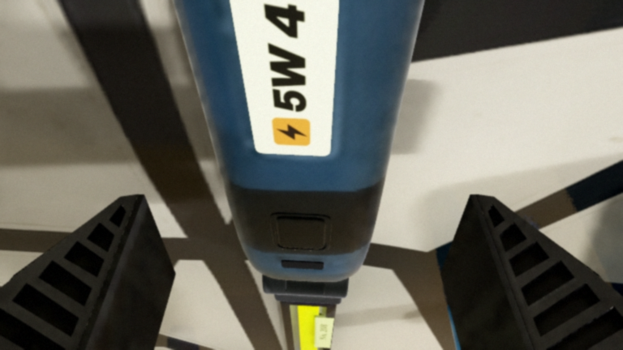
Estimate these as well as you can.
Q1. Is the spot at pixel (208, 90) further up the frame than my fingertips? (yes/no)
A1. Yes.

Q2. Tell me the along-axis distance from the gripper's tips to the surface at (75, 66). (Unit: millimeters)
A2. About 36 millimeters, forward only.

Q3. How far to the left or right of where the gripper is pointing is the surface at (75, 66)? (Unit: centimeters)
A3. Around 5.8 centimeters left.

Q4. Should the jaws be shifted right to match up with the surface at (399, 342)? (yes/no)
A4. Yes.

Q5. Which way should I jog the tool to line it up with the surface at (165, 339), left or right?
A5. The surface at (165, 339)? left.

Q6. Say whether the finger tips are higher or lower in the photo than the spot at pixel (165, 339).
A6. In the photo, the finger tips appear higher than the spot at pixel (165, 339).

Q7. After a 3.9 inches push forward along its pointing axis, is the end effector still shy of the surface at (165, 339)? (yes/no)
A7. No.

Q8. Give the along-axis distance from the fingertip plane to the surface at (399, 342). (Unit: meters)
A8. 0.056 meters along the approach axis.

